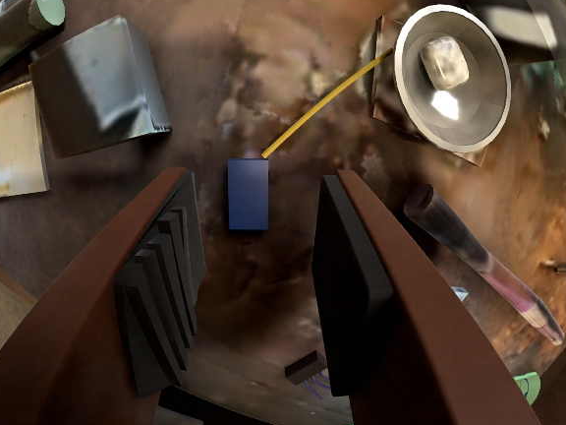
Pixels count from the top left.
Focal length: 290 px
depth from camera for the flat cream square at (11, 132)
(in cm) Just the number.
6.3
Can you measure the round lamp reflector at (430, 84) to the surface at (546, 125) (cm)? Just the number.
6.2
Which is the closer of the two, the round lamp reflector at (430, 84) or the surface at (337, 372)?
surface at (337, 372)
Is the surface at (209, 372) at a shallower depth than the small blue block at (245, 183)? (Y/N)
N
I want to know how far the surface at (535, 197) is from the camera. (in cm) Just the number.
8.5
Depth of the surface at (8, 131) from the viewer (cm)? Just the number.
6.3
